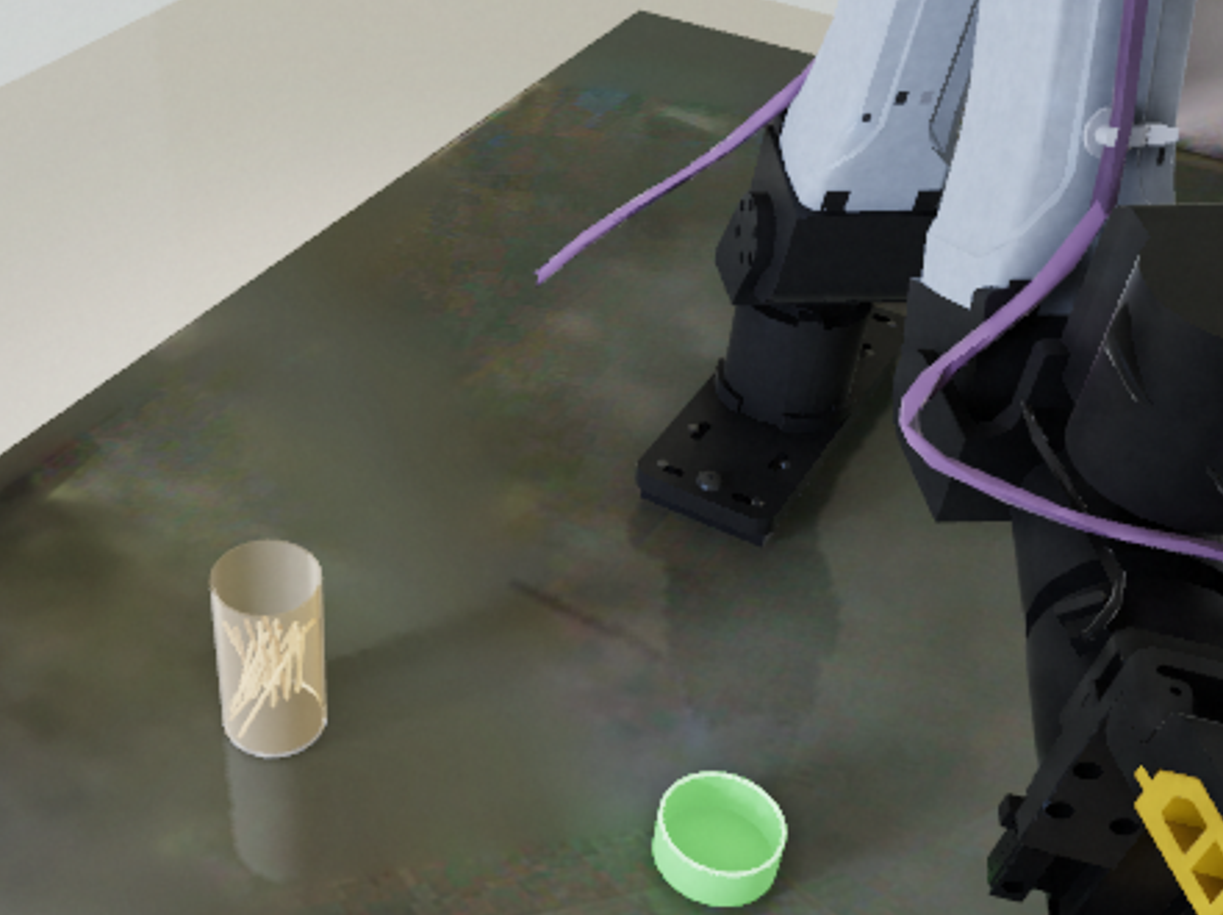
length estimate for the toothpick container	8.7 centimetres
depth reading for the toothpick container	56.4 centimetres
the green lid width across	4.5 centimetres
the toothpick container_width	4.1 centimetres
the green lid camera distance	56.3 centimetres
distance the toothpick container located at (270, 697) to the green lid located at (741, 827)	18.6 centimetres
